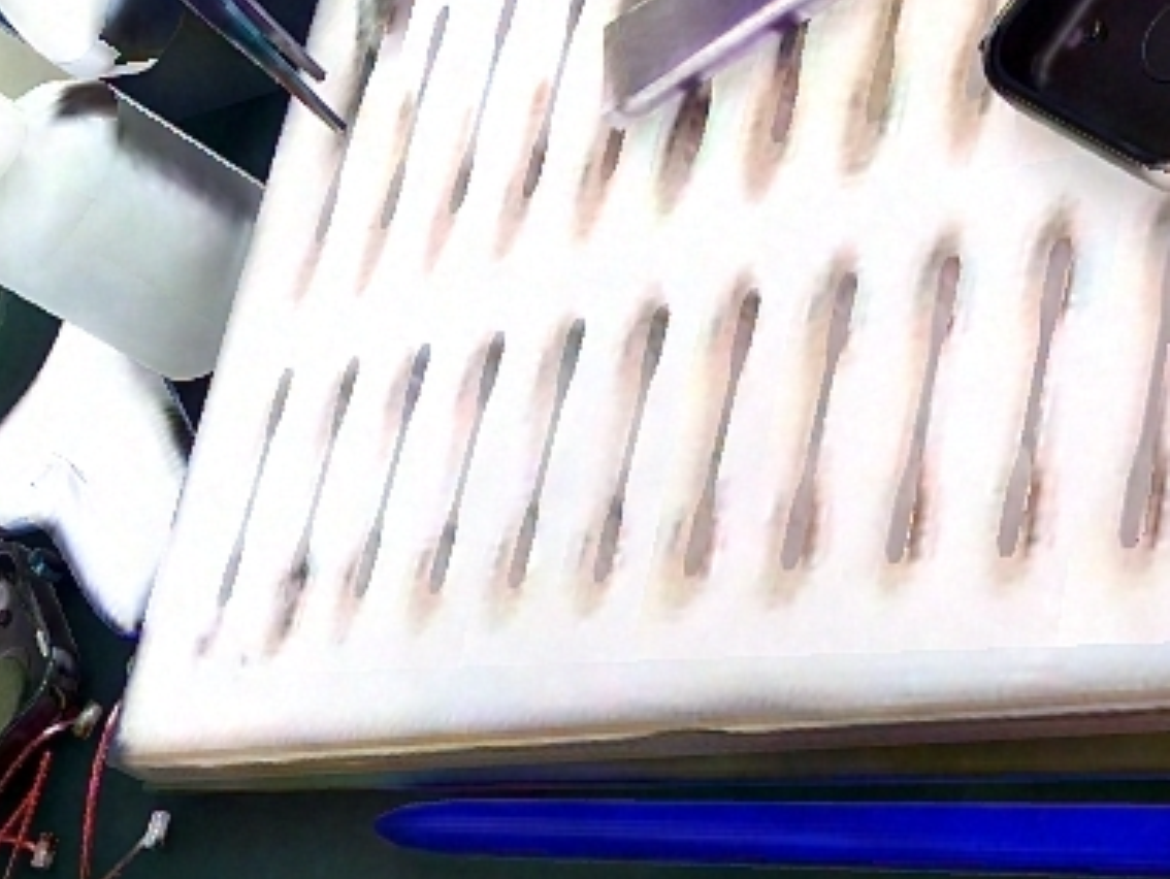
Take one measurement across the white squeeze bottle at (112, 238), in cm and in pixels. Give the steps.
Real size ≈ 3.9 cm
Edges: (65, 321), (176, 127)
Size in pixels = √((176 - 65)² + (321 - 127)²) = 224 px
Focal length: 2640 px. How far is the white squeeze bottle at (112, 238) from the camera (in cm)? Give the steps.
Depth = focal length · real size / size in pixels = 2640 · 3.9 / 224 = 46.0 cm
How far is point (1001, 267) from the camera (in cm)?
33.7
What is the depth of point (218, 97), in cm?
51.6
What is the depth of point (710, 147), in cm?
38.8
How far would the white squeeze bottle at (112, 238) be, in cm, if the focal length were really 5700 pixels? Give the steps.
Depth = focal length · real size / size in pixels = 5700 · 3.9 / 224 = 99.2 cm
